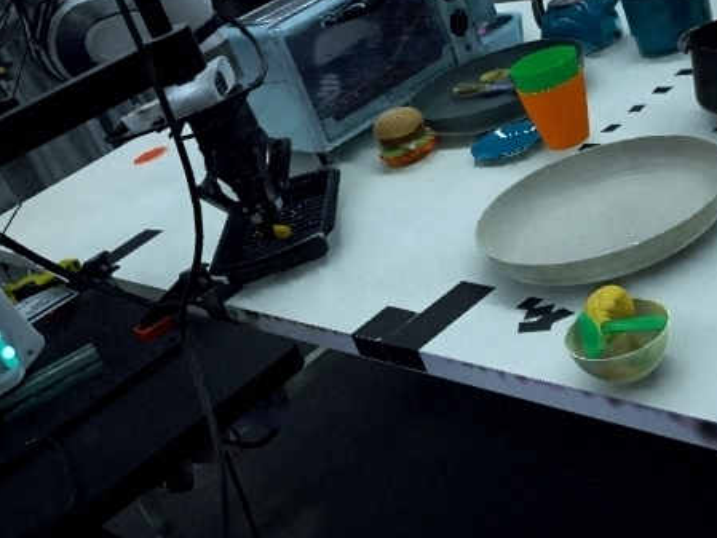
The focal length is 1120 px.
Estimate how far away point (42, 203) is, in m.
1.933
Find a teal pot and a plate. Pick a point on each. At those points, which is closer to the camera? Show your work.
Teal pot: at (676, 3), depth: about 142.3 cm
Plate: at (588, 227), depth: about 108.5 cm
Depths: 108.5 < 142.3
Answer: plate
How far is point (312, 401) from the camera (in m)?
2.605
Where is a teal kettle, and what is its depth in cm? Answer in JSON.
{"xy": [582, 26], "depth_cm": 155.8}
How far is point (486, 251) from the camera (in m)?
1.074
